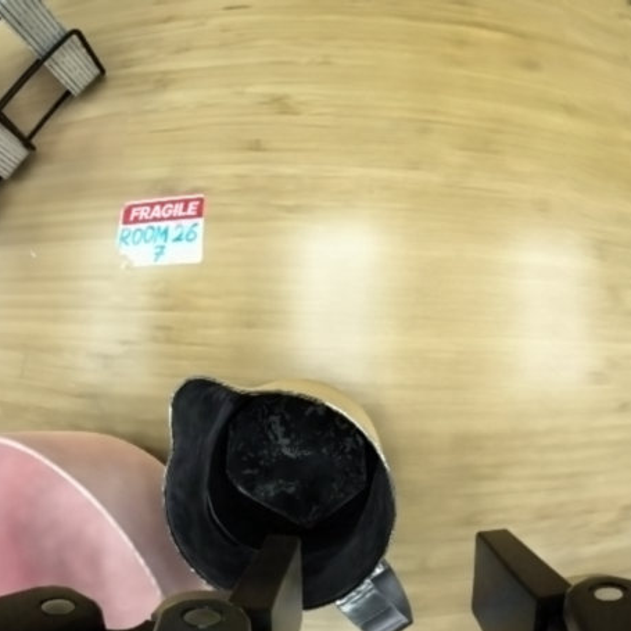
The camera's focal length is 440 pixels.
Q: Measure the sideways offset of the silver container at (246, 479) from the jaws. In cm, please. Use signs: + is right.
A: -5.7
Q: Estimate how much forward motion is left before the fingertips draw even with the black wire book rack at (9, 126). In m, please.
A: 0.064
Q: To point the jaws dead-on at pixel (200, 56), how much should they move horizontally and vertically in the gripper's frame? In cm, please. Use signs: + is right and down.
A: -10.1, -23.9
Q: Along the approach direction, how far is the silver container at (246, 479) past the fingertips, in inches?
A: 4.0
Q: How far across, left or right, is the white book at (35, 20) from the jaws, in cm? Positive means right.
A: -17.3
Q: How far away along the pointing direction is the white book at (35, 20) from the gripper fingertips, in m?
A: 0.027
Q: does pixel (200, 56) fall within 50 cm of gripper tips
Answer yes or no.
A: Yes.
